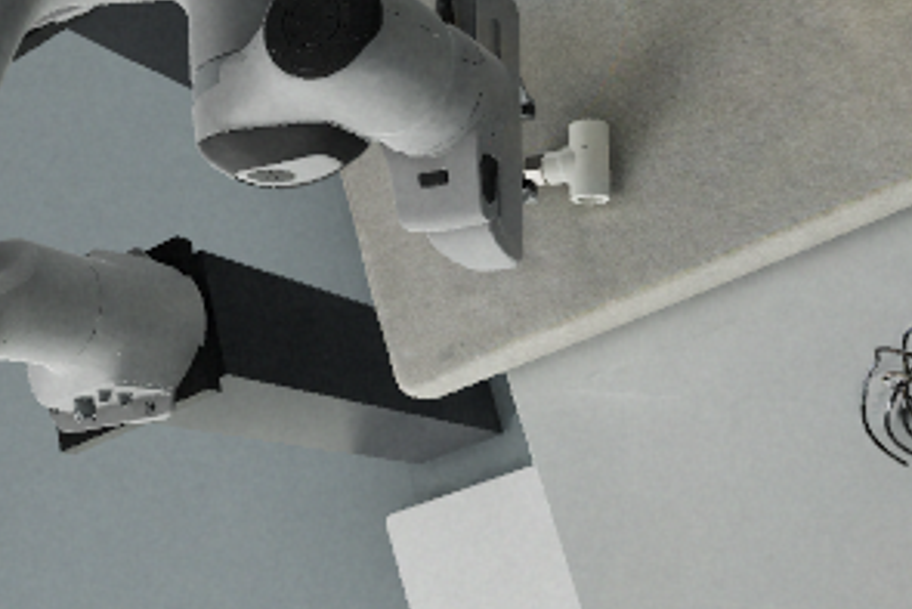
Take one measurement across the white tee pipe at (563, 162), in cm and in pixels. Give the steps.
Actual size: about 6.5 cm
Opposite edges: (525, 162), (609, 162)
Apparent size = 609 - 525 = 84 px
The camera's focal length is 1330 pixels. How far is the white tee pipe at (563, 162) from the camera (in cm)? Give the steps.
Distance = focal length * actual size / apparent size = 1330 * 6.5 / 84 = 102.9 cm
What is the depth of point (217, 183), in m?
2.252
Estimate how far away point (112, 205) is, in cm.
237.8
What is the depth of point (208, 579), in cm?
208.8
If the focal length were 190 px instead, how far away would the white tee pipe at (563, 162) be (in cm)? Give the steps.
Distance = focal length * actual size / apparent size = 190 * 6.5 / 84 = 14.7 cm
